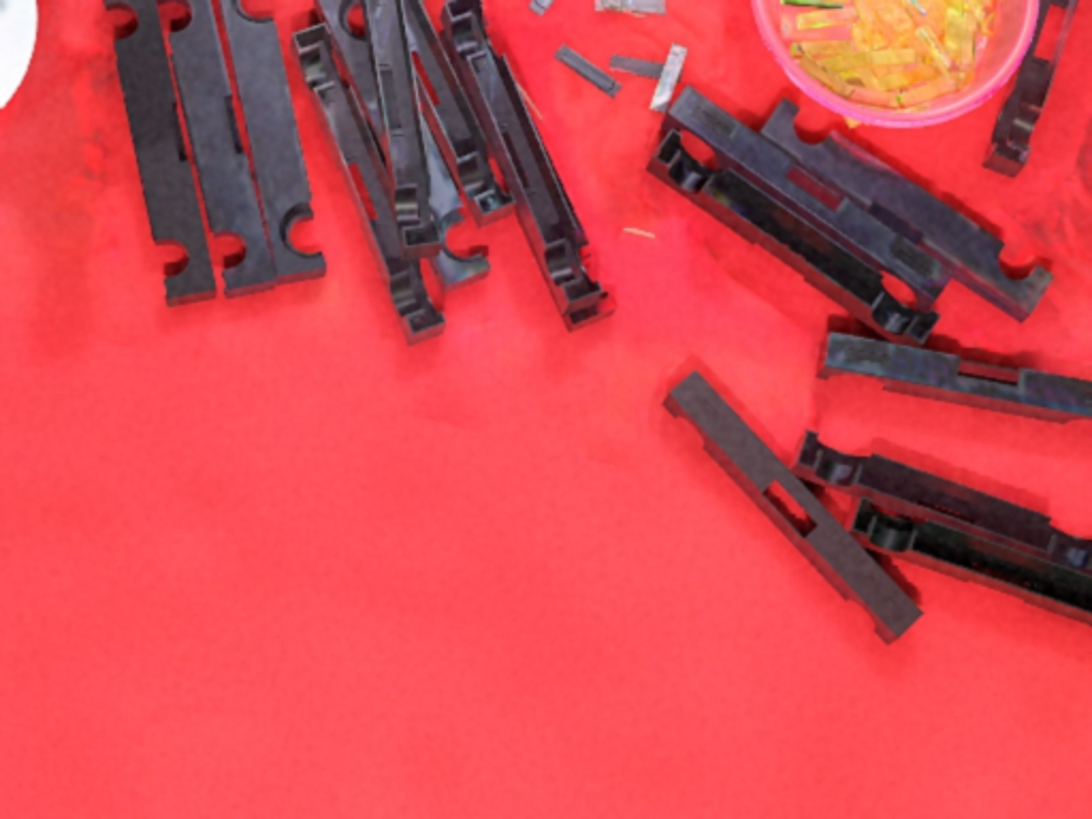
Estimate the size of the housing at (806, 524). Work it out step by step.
Real size ~ 19.1 cm
Edge pixels: (677, 386), (906, 630)
Size in the image = sqrt((906 - 677)**2 + (630 - 386)**2) = 335 px
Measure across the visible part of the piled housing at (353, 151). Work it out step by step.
Real size ~ 20.3 cm
Edge pixels: (305, 30), (429, 338)
Size in the image = sqrt((429 - 305)**2 + (338 - 30)**2) = 332 px
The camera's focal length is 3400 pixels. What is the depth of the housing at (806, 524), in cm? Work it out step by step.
Distance = focal length * real size / size in the image = 3400 * 19.1 / 335 = 193.9 cm
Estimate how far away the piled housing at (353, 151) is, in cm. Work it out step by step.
Distance = focal length * real size / size in the image = 3400 * 20.3 / 332 = 207.9 cm
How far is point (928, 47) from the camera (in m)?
2.03
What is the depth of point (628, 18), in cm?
203.2
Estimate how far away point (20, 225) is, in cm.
196.1
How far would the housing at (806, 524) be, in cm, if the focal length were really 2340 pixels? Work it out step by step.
Distance = focal length * real size / size in the image = 2340 * 19.1 / 335 = 133.4 cm
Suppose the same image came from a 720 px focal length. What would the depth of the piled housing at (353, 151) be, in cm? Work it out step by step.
Distance = focal length * real size / size in the image = 720 * 20.3 / 332 = 44.0 cm
